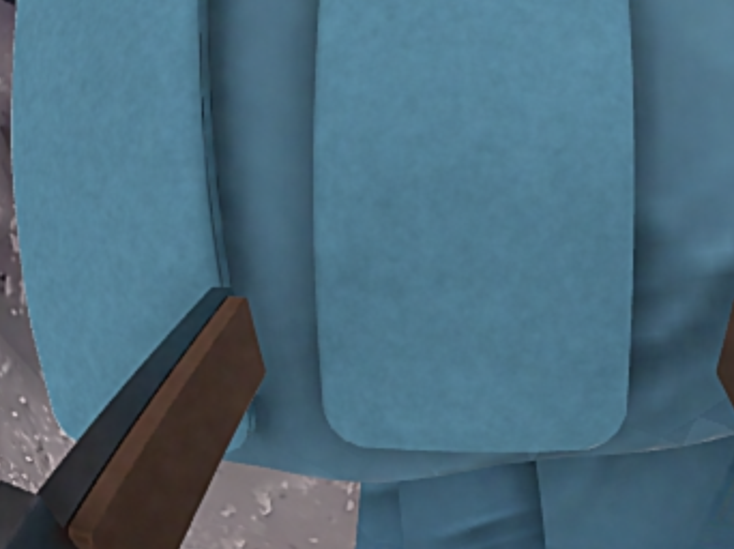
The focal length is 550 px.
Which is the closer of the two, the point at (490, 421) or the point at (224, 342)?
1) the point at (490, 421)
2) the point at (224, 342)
2
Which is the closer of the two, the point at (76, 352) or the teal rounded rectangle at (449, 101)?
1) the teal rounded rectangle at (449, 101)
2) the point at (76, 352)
1
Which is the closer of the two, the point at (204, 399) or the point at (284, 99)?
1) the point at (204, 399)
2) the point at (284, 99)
1
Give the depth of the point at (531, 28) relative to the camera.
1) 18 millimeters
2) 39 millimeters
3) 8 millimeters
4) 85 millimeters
4
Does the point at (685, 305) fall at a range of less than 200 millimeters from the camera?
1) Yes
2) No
1
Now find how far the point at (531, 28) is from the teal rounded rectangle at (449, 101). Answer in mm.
20 millimeters
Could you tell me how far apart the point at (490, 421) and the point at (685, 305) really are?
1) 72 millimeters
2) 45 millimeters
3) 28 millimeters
2
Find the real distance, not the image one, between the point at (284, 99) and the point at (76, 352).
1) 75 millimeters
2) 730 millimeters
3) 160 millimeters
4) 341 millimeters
1
